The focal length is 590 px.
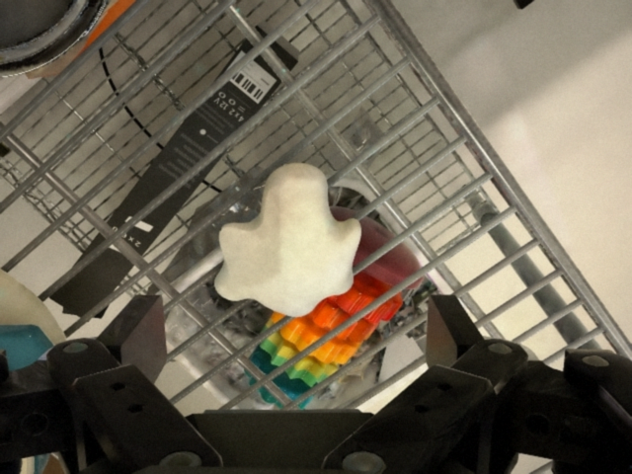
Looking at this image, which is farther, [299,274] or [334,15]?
[334,15]

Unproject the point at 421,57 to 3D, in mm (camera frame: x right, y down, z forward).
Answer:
(40, -69, 224)

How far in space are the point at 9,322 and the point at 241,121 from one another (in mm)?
504

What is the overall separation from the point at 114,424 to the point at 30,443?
0.04 metres

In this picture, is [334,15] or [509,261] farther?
[334,15]

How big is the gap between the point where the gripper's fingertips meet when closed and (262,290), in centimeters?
6.0

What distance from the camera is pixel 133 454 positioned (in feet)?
0.27

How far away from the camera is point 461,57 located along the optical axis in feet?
3.00

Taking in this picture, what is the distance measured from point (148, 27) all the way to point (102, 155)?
0.23 metres

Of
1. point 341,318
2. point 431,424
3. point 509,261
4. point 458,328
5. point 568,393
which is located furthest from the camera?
point 341,318

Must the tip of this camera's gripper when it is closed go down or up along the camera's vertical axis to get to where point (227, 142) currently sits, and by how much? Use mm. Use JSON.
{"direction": "up", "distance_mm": 62}

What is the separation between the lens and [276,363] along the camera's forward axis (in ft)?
2.36

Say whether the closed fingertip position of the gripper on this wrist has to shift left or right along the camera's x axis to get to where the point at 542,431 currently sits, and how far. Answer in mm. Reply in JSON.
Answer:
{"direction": "right", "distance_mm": 54}

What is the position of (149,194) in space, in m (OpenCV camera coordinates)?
(-0.211, -0.054, 0.741)

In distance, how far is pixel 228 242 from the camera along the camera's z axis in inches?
9.39

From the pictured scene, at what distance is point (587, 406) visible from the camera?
11.8 cm

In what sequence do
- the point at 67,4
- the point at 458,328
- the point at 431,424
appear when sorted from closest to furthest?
the point at 431,424 → the point at 458,328 → the point at 67,4

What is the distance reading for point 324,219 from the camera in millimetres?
232

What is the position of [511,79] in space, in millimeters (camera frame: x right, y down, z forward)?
(310, -250, 930)

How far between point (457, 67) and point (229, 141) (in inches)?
30.10

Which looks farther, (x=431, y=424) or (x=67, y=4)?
(x=67, y=4)

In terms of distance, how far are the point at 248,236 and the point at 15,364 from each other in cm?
9.8

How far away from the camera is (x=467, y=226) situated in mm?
899

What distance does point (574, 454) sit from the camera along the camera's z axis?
0.397 feet

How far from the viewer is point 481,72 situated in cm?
92.5

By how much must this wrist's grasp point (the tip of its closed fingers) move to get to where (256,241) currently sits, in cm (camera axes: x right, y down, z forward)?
(-1.8, -2.2, 5.0)

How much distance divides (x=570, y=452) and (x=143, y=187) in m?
0.68
